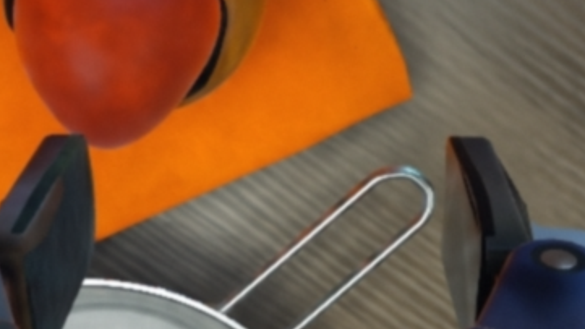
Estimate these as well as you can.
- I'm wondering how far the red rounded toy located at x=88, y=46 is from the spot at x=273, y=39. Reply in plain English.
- The real-world distance between the spot at x=273, y=39 and the red rounded toy located at x=88, y=46 is approximately 0.074 metres.
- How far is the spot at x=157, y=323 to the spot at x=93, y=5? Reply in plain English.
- The segment joining the spot at x=157, y=323 and the spot at x=93, y=5 has a length of 0.145 metres.
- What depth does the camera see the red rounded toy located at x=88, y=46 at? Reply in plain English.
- The distance between the lens and the red rounded toy located at x=88, y=46 is 0.165 metres.
